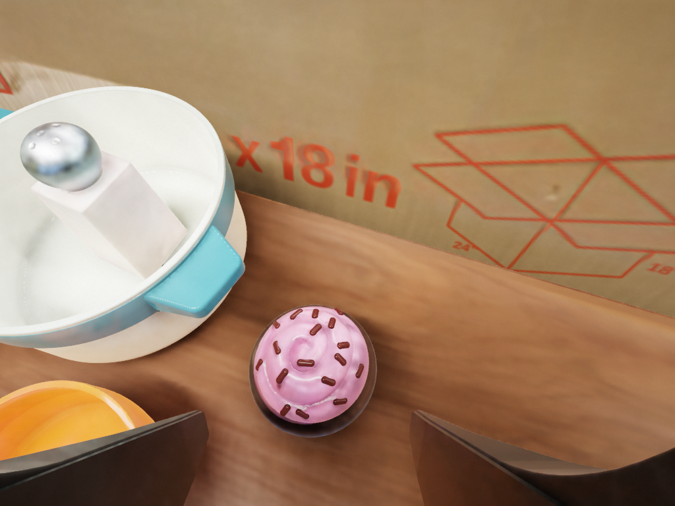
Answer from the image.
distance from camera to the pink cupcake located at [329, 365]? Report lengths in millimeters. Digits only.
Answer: 127
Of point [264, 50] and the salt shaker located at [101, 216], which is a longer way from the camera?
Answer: point [264, 50]
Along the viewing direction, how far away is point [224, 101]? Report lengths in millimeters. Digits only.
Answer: 220
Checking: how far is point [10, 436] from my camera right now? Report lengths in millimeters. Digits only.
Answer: 151
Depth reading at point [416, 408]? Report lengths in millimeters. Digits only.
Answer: 165
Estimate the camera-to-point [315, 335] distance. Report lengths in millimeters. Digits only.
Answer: 131
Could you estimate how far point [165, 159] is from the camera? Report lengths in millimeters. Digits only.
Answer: 223
